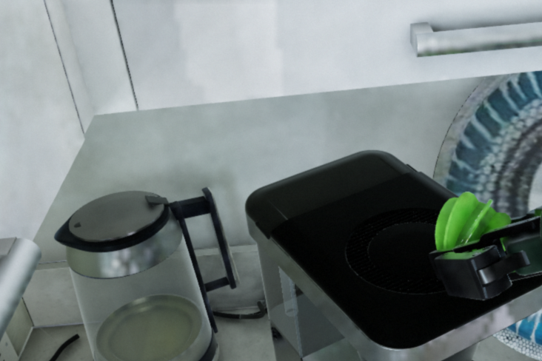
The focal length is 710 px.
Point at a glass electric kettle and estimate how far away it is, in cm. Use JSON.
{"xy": [137, 249], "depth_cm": 83.0}
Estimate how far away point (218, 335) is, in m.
1.04
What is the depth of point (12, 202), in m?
0.37
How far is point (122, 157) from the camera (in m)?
0.96
